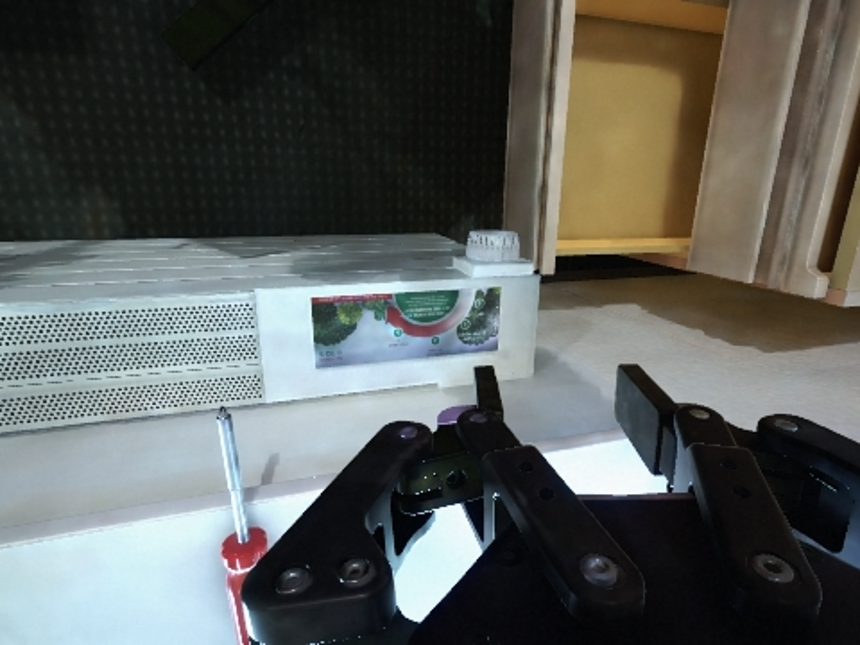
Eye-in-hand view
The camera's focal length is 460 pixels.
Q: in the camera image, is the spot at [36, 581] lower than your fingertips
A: Yes.
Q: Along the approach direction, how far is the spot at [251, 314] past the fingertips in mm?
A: 264
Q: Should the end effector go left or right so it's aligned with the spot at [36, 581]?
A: left
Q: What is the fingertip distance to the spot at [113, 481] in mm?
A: 369
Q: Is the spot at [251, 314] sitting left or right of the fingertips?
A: left
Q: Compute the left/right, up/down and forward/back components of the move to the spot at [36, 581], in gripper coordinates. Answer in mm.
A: left: 295, down: 163, forward: 60
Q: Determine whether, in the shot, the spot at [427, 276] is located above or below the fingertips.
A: Above.
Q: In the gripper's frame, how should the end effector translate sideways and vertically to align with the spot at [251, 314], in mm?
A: left: 237, down: 52
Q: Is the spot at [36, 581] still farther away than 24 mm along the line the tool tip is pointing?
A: Yes.
